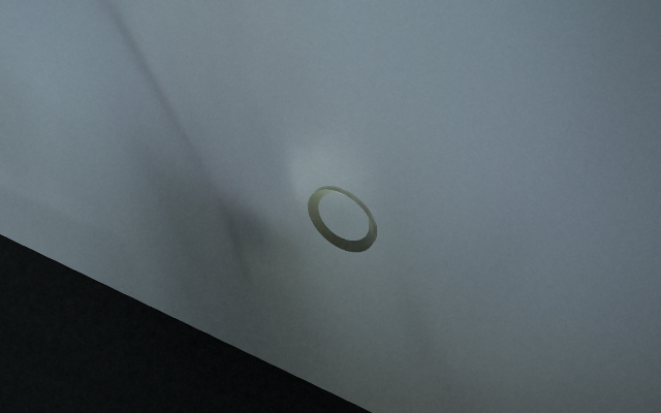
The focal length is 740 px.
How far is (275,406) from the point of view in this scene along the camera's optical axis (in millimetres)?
542

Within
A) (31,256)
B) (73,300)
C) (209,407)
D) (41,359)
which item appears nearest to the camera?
(209,407)

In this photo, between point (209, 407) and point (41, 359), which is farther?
point (41, 359)

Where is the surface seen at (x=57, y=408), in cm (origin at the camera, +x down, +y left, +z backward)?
(15.0, 20.3, -54.6)

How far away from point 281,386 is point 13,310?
24.5 cm

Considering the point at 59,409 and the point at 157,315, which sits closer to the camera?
the point at 59,409

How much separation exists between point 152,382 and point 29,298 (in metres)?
0.152

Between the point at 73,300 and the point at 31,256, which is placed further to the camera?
the point at 31,256

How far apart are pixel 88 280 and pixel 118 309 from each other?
0.160 ft

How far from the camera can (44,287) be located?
2.108 ft

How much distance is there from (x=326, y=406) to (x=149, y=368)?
143 mm

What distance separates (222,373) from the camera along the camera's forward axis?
567 mm

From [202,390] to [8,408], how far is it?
0.471ft

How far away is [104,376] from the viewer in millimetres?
567

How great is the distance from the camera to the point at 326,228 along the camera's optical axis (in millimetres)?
443

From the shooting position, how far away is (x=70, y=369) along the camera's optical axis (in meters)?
0.574

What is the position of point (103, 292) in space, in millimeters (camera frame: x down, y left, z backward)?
(74, 196, -636)

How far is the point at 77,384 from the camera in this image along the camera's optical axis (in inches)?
22.13

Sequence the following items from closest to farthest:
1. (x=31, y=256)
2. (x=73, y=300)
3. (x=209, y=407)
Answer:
(x=209, y=407) → (x=73, y=300) → (x=31, y=256)

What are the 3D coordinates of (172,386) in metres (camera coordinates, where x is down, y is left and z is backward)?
(0.137, 0.119, -0.558)

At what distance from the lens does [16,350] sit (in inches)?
23.20

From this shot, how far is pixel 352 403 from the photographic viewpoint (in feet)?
1.780

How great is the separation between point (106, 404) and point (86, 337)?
7.2cm
